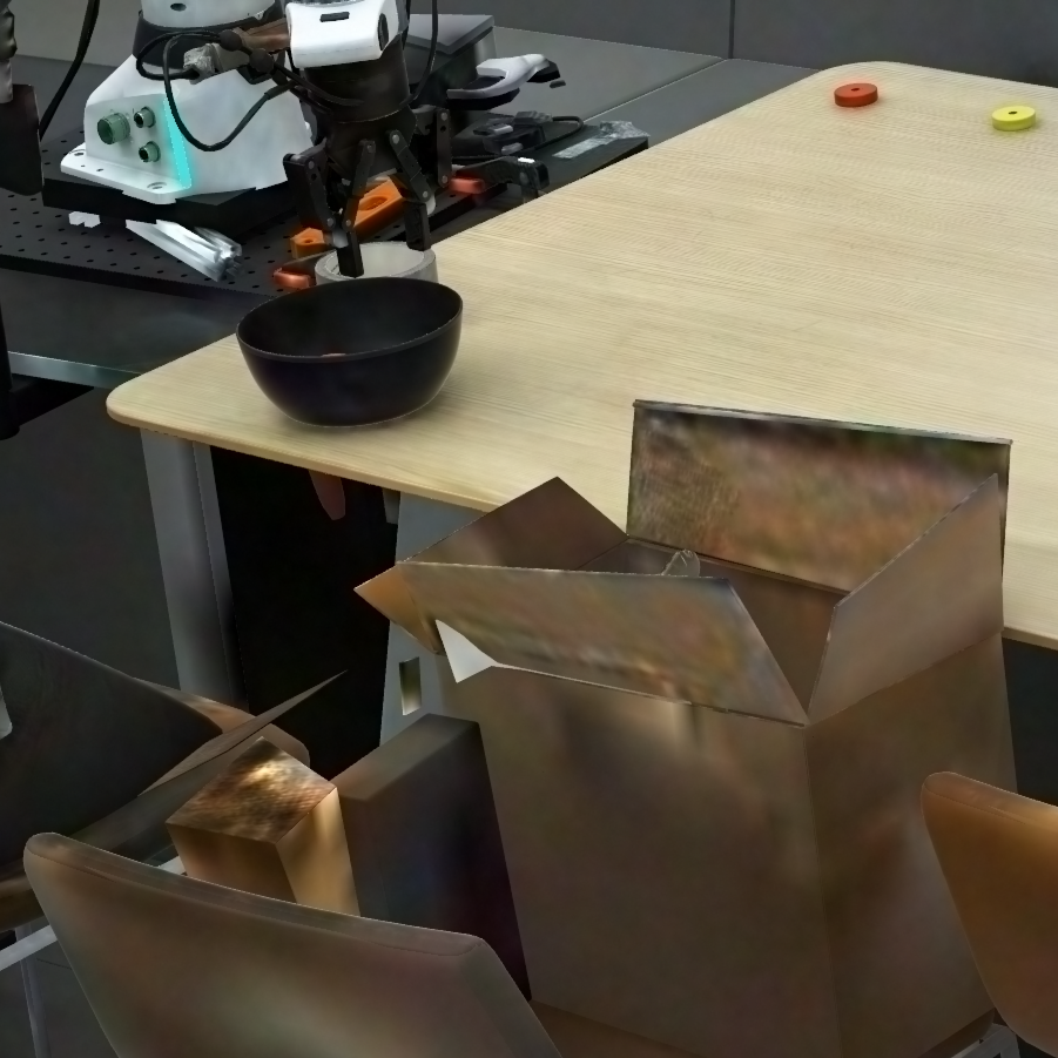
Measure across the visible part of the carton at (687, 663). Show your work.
True size ≈ 44.2 cm
Edges: (647, 1037), (716, 407)
Size in pixels = sqrt((716 - 647)^2 + (1037 - 407)^2) = 634 px
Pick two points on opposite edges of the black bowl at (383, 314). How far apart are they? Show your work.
True size ≈ 15.9 cm
Edges: (247, 367), (460, 337)
Size in pixels = sqrt((460 - 247)^2 + (367 - 337)^2) = 215 px
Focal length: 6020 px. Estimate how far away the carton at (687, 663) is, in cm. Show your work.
Depth = focal length * true size / size in pixels = 6020 * 44.2 / 634 = 419.7 cm
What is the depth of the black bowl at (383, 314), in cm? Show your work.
Depth = focal length * true size / size in pixels = 6020 * 15.9 / 215 = 445.2 cm
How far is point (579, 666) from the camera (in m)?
3.942
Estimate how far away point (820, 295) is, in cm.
460.5
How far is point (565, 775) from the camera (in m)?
3.998
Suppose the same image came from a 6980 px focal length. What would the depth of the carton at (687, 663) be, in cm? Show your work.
Depth = focal length * true size / size in pixels = 6980 * 44.2 / 634 = 486.6 cm
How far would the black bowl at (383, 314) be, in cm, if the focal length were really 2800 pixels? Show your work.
Depth = focal length * true size / size in pixels = 2800 * 15.9 / 215 = 207.1 cm
